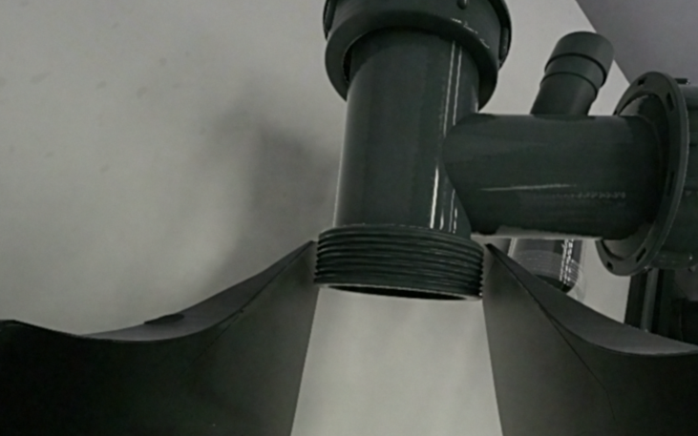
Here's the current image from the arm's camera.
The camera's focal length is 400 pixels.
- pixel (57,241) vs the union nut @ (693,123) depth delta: 2.5 inches
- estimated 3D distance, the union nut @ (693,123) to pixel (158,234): 7.8 inches
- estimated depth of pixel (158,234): 7.3 inches
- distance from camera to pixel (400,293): 6.3 inches
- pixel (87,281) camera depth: 6.7 inches
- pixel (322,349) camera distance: 8.2 inches
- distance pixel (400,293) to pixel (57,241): 5.2 inches
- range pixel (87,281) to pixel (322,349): 4.1 inches
